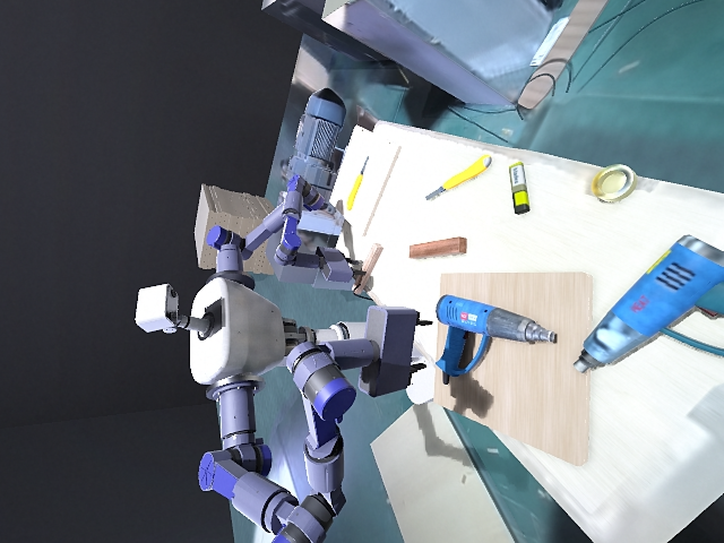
**Question:** Distance of the blue heat gun at (465, 315) from the lens? [cm] A rough figure will do.
**Answer:** about 72 centimetres

**Question:** Depth estimate for the brown wooden block at (377, 251), please. [cm] A rough figure will do.
**Answer:** about 113 centimetres

**Question:** Tell me if the spot at (471, 457) is nearer to the camera than 90 centimetres.
**Answer:** nope

**Question:** What is the true 3D distance from the brown wooden block at (377, 251) to the blue heat gun at (465, 315)? [cm] A rough figure will do.
**Answer:** about 48 centimetres

**Question:** The spot at (396, 326) is how far from the spot at (471, 457)? [cm] A rough figure will do.
**Answer:** about 149 centimetres

**Question:** How far from the camera would you say the spot at (396, 326) is? [cm] A rough figure will do.
**Answer:** about 55 centimetres

**Question:** Given 200 centimetres, is the spot at (208, 370) nearer the camera than that?
**Answer:** yep

**Question:** depth of the spot at (226, 395)
[cm] A rough figure will do.
**Answer:** about 92 centimetres

